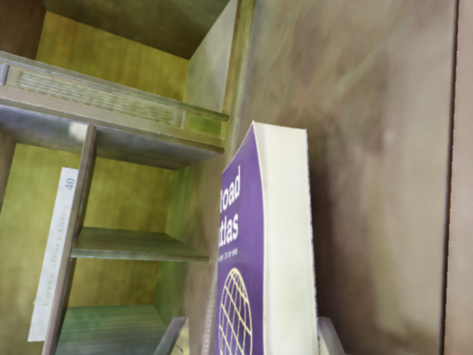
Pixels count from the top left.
lateral delta fingertips to point [217, 50]
Use millimetres.
Answer:
53 left
tcp to point [41, 140] along the approach axis, how far
Use millimetres. Leave out the unit.
Answer:
244
left/right + up/down from the gripper axis to point [41, 140]
Use millimetres.
Answer:
277 left and 106 up
Ignoring left-right and up-down, how far ahead of the fingers along the gripper's pointing direction is point [217, 50]? Use millimetres. Leave out the unit.
Answer:
268
Whether point [199, 266] is to the gripper's right.
Answer:
no
Looking at the wrist camera feed, what's the up/down separation between point [217, 50] and the gripper's pointing line? Use millimetres.
Answer:
226 up
